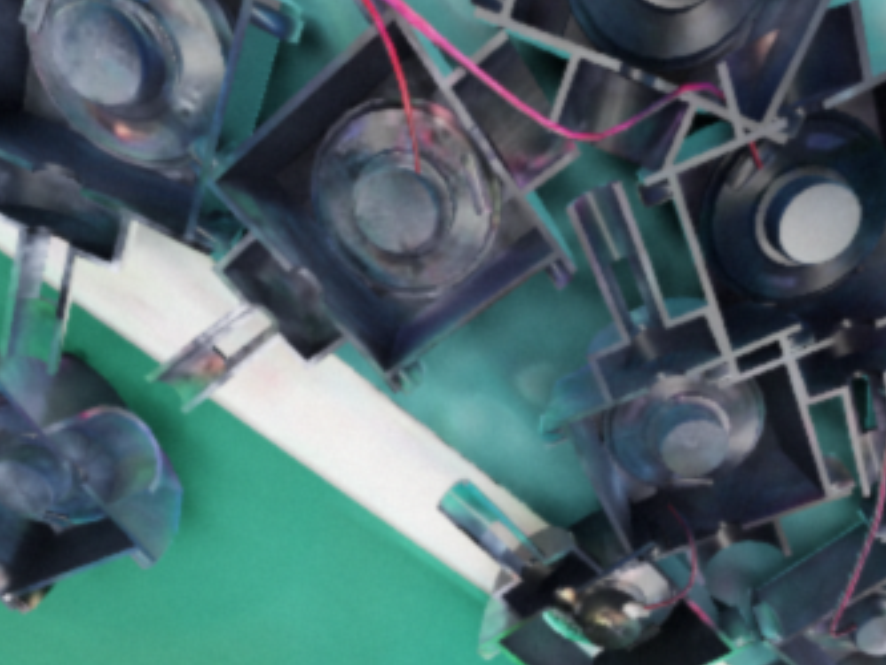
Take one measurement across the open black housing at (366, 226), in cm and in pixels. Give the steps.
Physical span ≈ 7.0 cm
Opposite edges: (215, 155), (508, 292)
Span in pixels = √((508 - 215)² + (292 - 155)²) = 323 px
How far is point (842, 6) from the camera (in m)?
0.12
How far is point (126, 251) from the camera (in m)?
0.15
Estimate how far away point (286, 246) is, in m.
0.15
